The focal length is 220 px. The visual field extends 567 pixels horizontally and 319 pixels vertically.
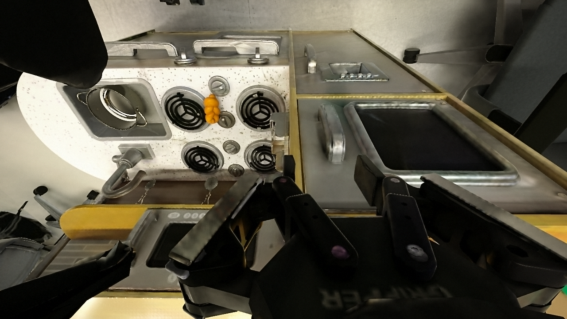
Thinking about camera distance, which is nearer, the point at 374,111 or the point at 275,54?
the point at 374,111

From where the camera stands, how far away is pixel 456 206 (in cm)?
10.2

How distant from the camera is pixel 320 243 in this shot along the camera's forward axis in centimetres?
7.5

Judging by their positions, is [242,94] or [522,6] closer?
[242,94]

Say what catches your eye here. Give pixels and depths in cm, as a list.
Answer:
- silver pot (110, 102): 65.7 cm
- faucet (138, 177): 56.0 cm
- orange toy (210, 118): 57.0 cm

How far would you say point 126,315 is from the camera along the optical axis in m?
0.399

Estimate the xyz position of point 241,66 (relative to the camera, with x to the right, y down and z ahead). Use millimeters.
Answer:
(-102, -224, 522)

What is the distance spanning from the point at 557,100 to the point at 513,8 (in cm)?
60.1

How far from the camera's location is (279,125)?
0.329 meters

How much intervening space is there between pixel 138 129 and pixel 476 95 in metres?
1.073

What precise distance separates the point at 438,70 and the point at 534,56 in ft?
1.596

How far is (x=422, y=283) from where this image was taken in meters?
0.067

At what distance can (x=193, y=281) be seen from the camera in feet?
0.235

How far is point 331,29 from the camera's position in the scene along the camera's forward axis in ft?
3.136

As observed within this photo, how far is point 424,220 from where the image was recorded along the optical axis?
0.391 feet

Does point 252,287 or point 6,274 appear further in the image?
point 6,274

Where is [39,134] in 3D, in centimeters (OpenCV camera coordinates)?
(-74.3, -7.5, 65.8)
